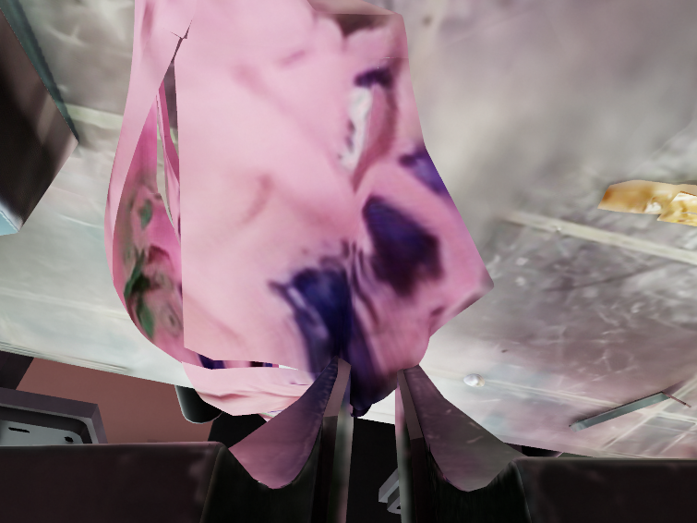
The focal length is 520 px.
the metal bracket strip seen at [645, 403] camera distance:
33.9 cm.
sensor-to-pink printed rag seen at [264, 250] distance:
12.9 cm.
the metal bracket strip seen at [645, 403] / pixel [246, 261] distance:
32.6 cm.
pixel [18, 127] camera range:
19.6 cm.
